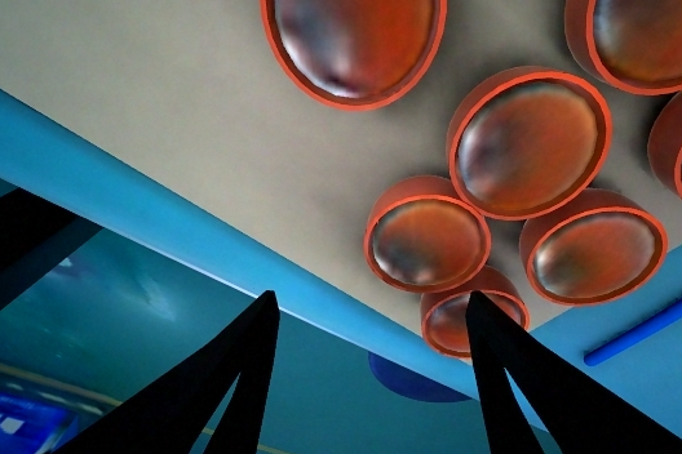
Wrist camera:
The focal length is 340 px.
Input: Give me the depth of the blue pen located at (x=638, y=334). No need to be exact.
Output: 0.22 metres
Input: How far must the end effector move forward until its tips are level with the spot at (x=506, y=130)? No need to be exact.
Output: 0.03 metres
Input: From where this photo was taken, how far away is the orange hemispherical shell located at (x=430, y=228)? No need to be exact.
Output: 0.14 metres
Input: Align with the spot at (x=681, y=1): left or right?
Output: right
Input: Need the left-right offset of the blue pen located at (x=638, y=334) wrt the fingertips. No need to be exact.
Output: 0.18 metres right
